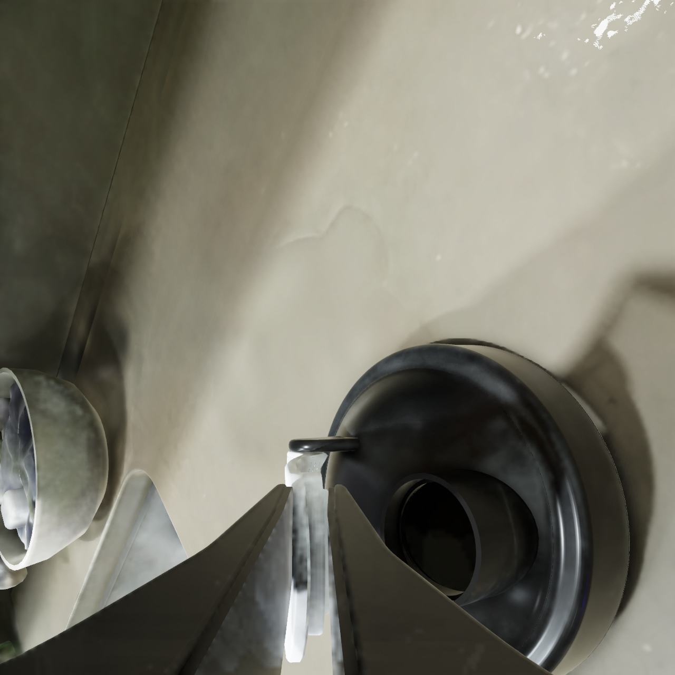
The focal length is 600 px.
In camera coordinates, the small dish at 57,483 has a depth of 0.341 meters.
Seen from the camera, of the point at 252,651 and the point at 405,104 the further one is the point at 405,104.
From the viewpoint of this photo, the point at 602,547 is 0.134 meters away.
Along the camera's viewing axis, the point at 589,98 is 0.154 meters out.
